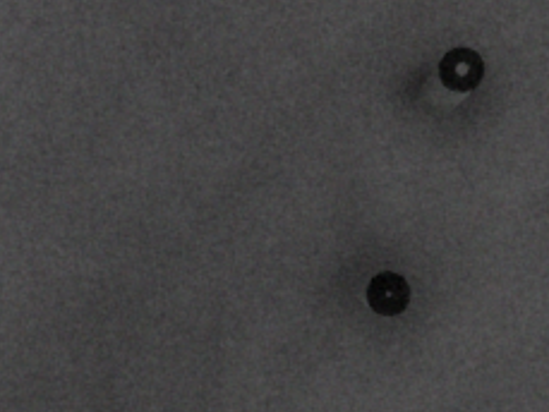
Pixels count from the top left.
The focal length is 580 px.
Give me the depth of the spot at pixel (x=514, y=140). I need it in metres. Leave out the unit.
0.121

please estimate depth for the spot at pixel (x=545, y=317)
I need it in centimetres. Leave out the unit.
11.7

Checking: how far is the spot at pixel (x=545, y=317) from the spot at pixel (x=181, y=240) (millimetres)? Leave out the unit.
75

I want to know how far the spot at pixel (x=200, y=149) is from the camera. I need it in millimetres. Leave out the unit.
123

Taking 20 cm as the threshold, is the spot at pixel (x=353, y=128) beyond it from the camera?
No

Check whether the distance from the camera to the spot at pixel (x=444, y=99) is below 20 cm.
Yes

